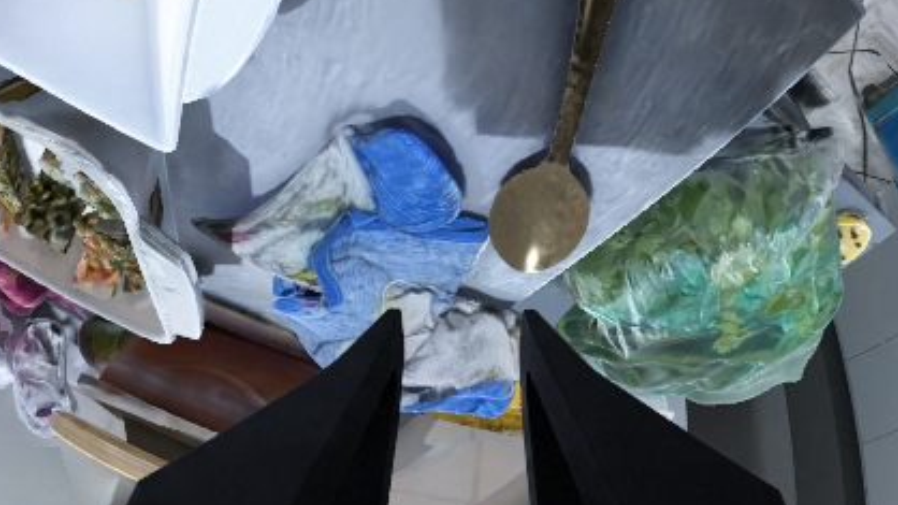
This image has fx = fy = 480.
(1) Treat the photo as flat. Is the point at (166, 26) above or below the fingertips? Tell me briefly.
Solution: The point at (166, 26) appears above the fingertips in the photo.
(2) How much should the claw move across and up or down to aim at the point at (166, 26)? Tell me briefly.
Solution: I'd say 8.3cm to the left and 7.1cm up.
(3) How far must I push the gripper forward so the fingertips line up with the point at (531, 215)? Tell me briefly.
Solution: 8.6cm.
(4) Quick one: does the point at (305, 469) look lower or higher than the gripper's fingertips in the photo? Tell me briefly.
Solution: In the photo, the point at (305, 469) appears lower than the gripper's fingertips.
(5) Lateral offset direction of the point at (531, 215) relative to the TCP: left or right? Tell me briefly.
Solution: From what I can see, right.
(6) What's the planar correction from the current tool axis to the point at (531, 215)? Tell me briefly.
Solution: It's 2.8cm to the right and 1.6cm down.
